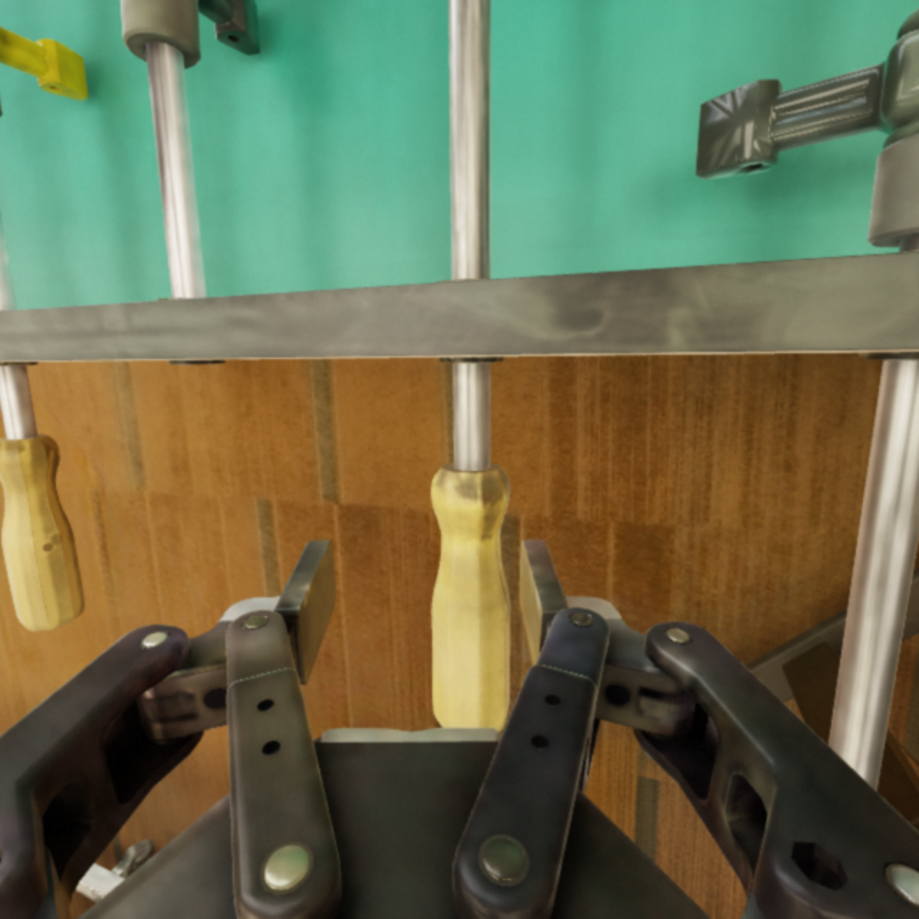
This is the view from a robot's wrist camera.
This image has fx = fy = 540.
**Question:** Estimate the sideways and vertical offset of point (x=711, y=45) from the gripper's line of sight. Tell me briefly.
**Answer:** Correction is 12.2 cm right and 18.1 cm up.

**Question:** Which of the rod at (x=177, y=49) and the foosball rod at (x=465, y=546) is closer to the fingertips of the robot arm? Tell me briefly.
**Answer:** The foosball rod is nearer.

**Question:** Would you say point (x=718, y=140) is left or right of the gripper? Tell me briefly.
**Answer:** Going by the photo, right.

**Question:** In the wrist-mounted camera's frame, is an up or a down shift needed to point at point (x=764, y=109)? Tell me briefly.
**Answer:** Up in the wrist-cam view.

**Question:** How far in front of the tool tip does point (x=718, y=140) sit along the approach axis, ignoring sideways offset? Tell me briefly.
**Answer:** It's 7.4 cm.

**Question:** How far to the left or right of where the gripper is pointing is point (x=764, y=109)? Tell me briefly.
**Answer:** About 11.4 cm right.

**Question:** how far forward must the claw go to be level with point (x=764, y=109)
Tell me briefly.
**Answer:** 6.4 cm or so.

